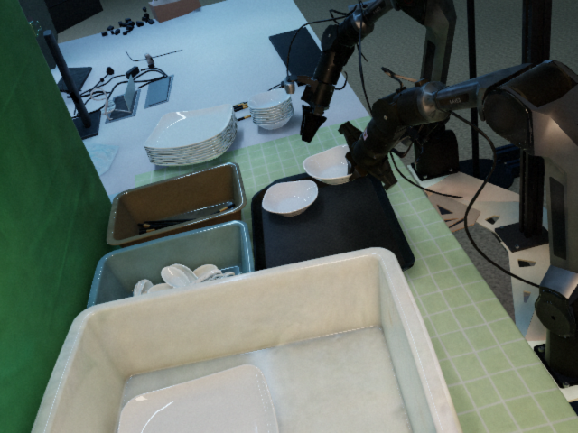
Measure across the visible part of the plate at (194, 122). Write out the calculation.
Physical size ≈ 23.6 cm
Opposite edges: (150, 134), (229, 121)
Apparent size = √((229 - 150)² + (134 - 121)²) = 80 px
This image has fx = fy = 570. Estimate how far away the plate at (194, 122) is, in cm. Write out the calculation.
Distance from the camera = focal length · physical size / apparent size = 570 · 23.6 / 80 = 168.2 cm
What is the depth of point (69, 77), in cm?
189.5
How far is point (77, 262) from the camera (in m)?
1.088
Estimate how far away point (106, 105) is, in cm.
202.6
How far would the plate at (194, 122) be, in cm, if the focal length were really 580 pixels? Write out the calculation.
Distance from the camera = focal length · physical size / apparent size = 580 · 23.6 / 80 = 171.1 cm
